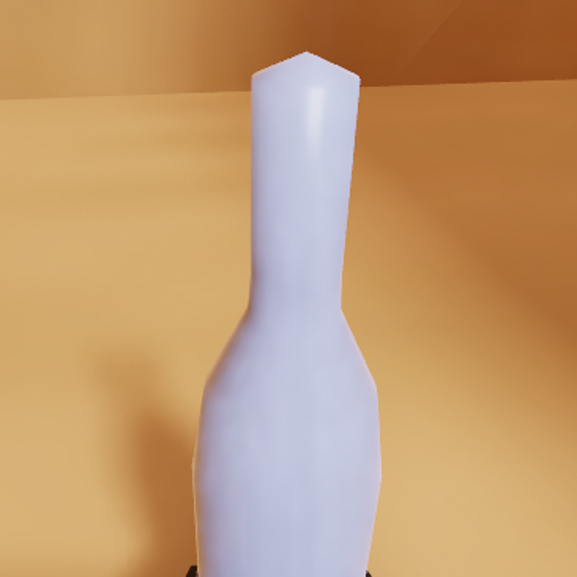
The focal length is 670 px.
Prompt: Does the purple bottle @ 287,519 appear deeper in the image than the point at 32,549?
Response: no

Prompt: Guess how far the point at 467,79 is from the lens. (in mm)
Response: 467 mm

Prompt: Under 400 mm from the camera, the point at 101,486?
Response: yes

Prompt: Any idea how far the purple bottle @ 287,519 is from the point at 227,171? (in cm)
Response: 26.5 cm

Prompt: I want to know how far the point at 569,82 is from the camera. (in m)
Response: 0.474 m

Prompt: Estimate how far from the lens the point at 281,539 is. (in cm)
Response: 7.5 cm

